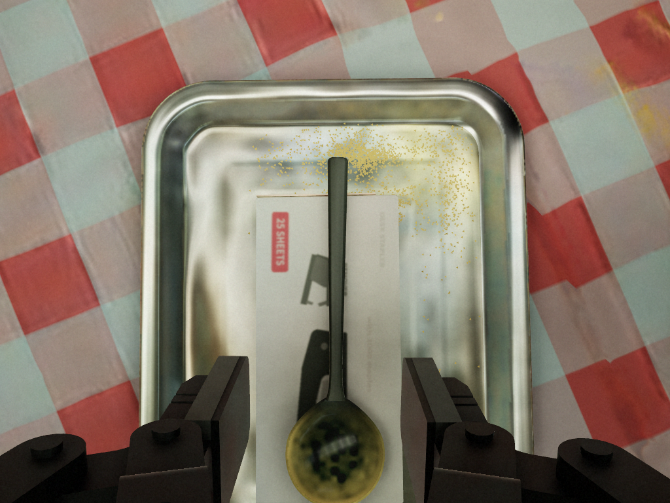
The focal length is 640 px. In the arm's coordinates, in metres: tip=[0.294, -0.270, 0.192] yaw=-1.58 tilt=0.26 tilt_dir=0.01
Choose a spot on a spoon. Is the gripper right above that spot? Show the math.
Spoon: pixel (334, 427)
Spot straight below the gripper: (329, 357)
Error right in the picture ≈ 0.002 m
Error up in the picture ≈ -0.028 m
Picture right, in the arm's axes = (cos(yaw), sin(yaw)) = (cos(-1.58), sin(-1.58)) = (-0.009, -1.000)
Picture up, in the arm's axes = (-sin(yaw), cos(yaw)) = (1.000, -0.009)
Move = error right × picture right + error up × picture up = 0.002 × (-0.009, -1.000) + (-0.028) × (1.000, -0.009) = (-0.028, -0.002) m
New position = tip + move = (0.294, -0.270) + (-0.028, -0.002) = (0.266, -0.272) m
Length of the move = √((-0.028)² + (-0.002)²) = 0.028 m
Lined up (within 0.02 m)? 0.028 ≥ 0.02, so no
